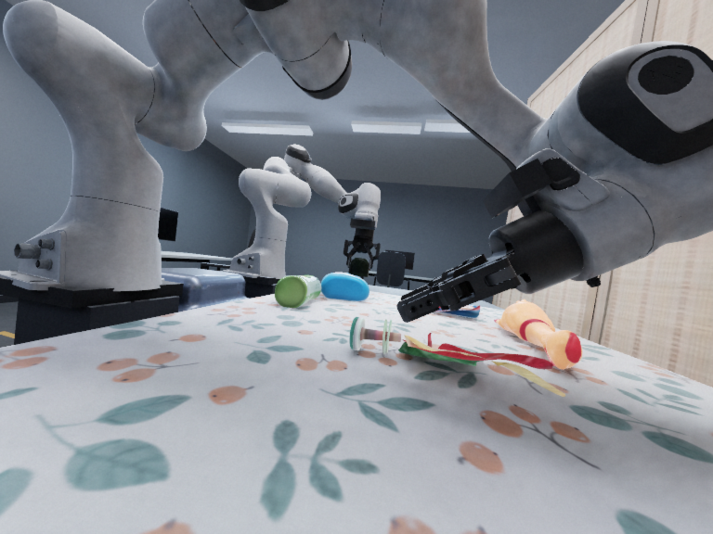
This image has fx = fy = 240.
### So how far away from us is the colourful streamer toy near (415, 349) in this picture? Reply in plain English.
In camera coordinates, the colourful streamer toy near (415, 349) has a depth of 0.287m.

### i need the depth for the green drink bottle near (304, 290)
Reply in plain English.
From the lens, the green drink bottle near (304, 290) is about 0.477m away.

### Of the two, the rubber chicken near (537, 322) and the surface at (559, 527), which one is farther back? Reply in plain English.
Between the surface at (559, 527) and the rubber chicken near (537, 322), the one that lies farther from the camera is the rubber chicken near (537, 322).

